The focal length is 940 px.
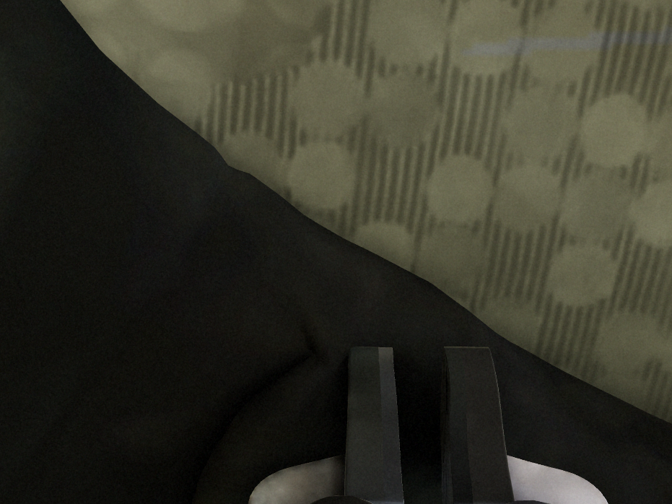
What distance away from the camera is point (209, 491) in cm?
13.6

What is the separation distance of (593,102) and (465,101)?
24mm

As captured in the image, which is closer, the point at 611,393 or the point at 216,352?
the point at 216,352

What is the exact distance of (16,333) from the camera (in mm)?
130

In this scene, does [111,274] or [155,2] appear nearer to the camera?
[111,274]

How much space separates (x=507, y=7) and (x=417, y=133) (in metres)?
0.03

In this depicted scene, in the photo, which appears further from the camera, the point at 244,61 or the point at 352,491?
the point at 244,61

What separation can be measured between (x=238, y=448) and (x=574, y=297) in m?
0.09

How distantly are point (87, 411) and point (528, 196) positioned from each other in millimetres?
92

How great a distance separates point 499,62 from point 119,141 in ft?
0.24

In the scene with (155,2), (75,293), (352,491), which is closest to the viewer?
(352,491)

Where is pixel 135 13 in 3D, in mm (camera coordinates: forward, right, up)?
(168, -36, 42)

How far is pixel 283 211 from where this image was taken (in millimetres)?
147

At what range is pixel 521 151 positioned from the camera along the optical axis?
0.18m

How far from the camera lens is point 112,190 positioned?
13.3 cm

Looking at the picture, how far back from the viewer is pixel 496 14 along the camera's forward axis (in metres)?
0.17

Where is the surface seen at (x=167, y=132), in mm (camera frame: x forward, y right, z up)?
(139, -25, 18)

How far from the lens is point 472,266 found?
0.618 ft

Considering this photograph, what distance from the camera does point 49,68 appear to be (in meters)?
0.13

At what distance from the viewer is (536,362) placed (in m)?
0.17

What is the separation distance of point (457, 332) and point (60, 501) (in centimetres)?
6.6

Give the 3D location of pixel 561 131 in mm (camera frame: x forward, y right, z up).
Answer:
(176, 43, 23)

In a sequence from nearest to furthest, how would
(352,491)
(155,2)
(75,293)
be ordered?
(352,491) < (75,293) < (155,2)
